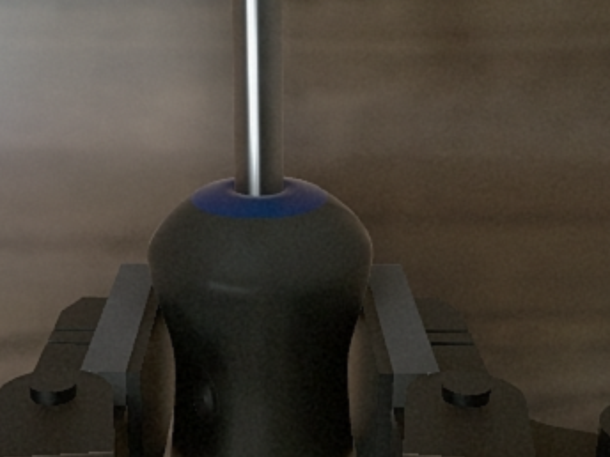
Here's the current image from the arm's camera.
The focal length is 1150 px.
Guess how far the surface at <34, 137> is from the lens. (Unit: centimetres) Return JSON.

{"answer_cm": 17.4}

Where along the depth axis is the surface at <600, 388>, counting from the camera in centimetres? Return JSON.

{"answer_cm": 19.1}

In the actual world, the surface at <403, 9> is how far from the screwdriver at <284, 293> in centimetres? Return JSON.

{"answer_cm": 5.7}

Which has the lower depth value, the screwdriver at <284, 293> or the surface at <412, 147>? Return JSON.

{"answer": "screwdriver at <284, 293>"}

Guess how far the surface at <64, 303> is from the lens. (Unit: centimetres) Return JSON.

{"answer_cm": 18.4}

